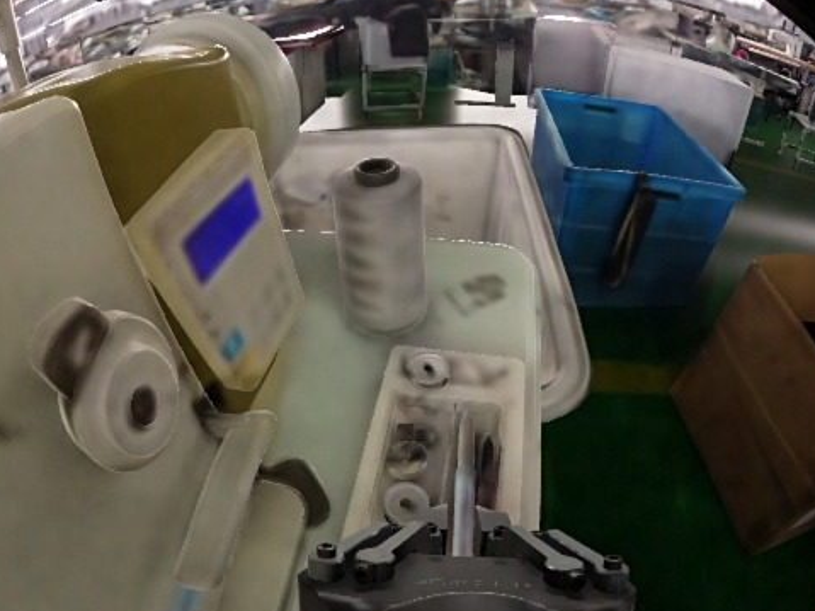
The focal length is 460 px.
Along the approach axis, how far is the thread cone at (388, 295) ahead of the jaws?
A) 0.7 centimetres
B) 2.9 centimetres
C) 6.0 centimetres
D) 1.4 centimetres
C)
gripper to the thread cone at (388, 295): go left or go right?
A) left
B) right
A)
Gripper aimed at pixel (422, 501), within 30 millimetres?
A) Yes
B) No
A)
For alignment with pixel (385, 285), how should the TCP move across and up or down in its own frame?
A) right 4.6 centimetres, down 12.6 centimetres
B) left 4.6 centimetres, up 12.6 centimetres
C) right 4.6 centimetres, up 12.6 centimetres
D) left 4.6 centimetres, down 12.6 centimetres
B)
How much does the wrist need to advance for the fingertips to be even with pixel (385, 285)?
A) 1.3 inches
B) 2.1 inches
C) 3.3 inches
B)
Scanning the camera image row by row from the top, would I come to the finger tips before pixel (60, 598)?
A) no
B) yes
B)
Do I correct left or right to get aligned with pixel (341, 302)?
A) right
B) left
B)
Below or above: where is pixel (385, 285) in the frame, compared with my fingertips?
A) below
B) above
B)
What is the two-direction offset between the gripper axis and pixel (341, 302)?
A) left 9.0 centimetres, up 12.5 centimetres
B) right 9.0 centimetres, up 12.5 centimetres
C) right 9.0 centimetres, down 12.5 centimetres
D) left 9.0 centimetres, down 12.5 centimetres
A)
